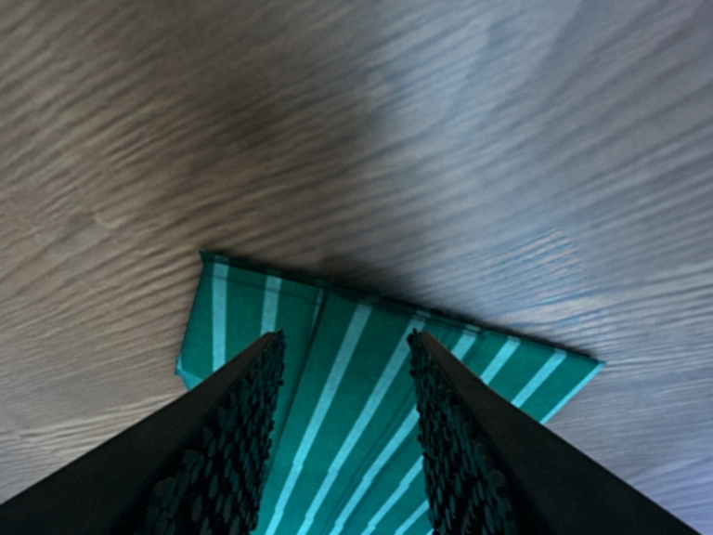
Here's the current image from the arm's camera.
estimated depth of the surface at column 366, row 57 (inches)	4
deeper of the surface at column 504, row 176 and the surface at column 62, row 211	surface at column 62, row 211
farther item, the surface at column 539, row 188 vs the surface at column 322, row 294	surface at column 322, row 294
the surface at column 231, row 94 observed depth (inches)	5
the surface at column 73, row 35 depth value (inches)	4
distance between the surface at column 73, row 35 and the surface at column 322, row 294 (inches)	5
